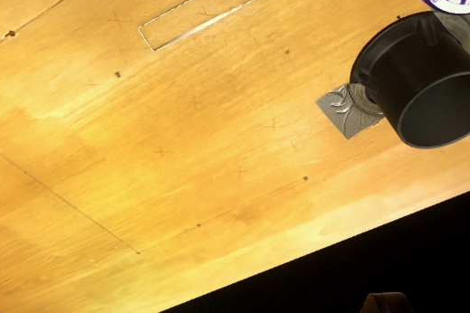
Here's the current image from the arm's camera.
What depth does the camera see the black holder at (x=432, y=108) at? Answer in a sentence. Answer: The distance from the camera to the black holder at (x=432, y=108) is 16.5 in.
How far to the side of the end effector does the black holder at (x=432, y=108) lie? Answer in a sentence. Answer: Measured sideways from the fingers, the position of the black holder at (x=432, y=108) is 9.1 in to the right.
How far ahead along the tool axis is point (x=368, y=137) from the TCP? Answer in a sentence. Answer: Only counting the approach direction, point (x=368, y=137) is forward of the fingertip plane by 11.9 in.
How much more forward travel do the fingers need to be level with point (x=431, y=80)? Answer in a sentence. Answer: The approach depth from the fingertips to point (x=431, y=80) is about 9.1 in.
